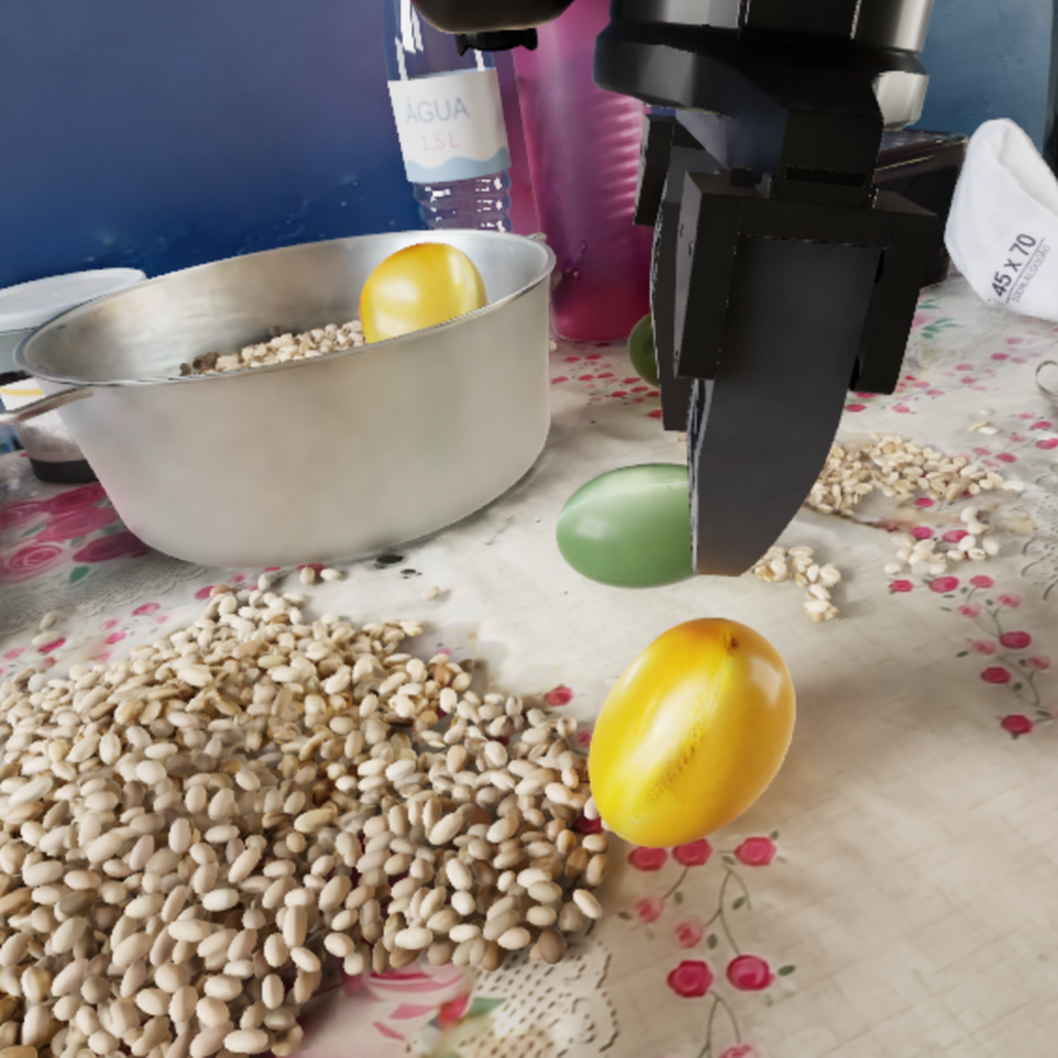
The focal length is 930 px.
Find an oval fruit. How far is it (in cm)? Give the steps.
Position in the image: (676, 759)
Edge pixels: (608, 826), (771, 643)
Apparent size = sqrt((771 - 608)^2 + (826 - 643)^2) = 245 px
True size: about 7.3 cm
Distance = focal length * true size / apparent size = 930 * 7.3 / 245 = 27.7 cm
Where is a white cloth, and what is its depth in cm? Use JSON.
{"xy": [1000, 227], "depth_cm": 67.0}
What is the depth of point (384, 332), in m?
0.505
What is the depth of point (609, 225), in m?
0.703
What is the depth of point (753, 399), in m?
0.170
